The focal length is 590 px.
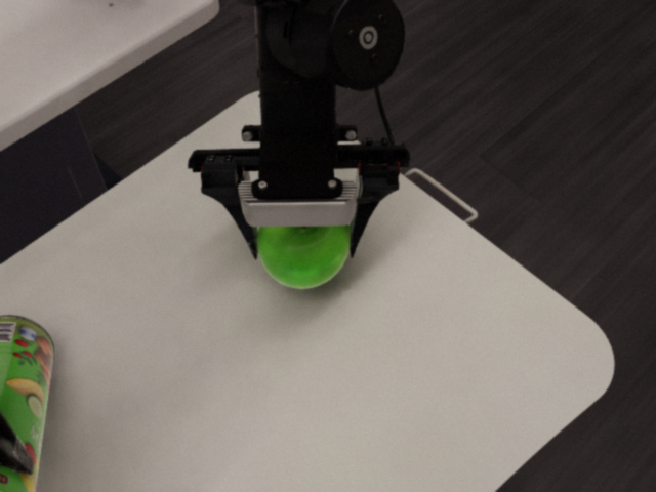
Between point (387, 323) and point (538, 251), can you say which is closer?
point (387, 323)

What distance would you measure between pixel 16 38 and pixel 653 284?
1.252 m

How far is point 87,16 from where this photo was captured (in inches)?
23.50

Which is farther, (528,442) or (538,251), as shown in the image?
(538,251)

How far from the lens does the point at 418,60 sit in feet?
5.313

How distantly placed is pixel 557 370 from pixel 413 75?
4.031 ft

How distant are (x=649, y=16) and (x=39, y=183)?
5.544 feet

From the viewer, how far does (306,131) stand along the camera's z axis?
435 millimetres

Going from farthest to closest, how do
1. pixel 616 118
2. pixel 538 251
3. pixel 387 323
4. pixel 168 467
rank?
pixel 616 118
pixel 538 251
pixel 387 323
pixel 168 467

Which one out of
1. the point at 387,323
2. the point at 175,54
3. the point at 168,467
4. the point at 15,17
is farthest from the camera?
the point at 175,54

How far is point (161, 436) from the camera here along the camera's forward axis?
18.74 inches

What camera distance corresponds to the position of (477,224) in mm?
1354

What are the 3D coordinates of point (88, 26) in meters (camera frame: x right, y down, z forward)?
(-0.238, -0.218, 0.590)

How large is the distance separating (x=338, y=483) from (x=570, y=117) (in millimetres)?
1322

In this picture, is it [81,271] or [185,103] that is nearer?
[81,271]

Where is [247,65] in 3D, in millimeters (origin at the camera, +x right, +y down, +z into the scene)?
(-219, -492, 1617)

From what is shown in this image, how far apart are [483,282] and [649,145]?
1.165m

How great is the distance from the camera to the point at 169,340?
51.7 centimetres

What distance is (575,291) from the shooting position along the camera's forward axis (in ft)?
4.159

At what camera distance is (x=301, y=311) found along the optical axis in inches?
20.86

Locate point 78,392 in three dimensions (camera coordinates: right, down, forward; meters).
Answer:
(-0.208, 0.122, 0.494)

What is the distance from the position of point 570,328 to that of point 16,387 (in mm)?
437

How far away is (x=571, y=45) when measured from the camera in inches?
64.76
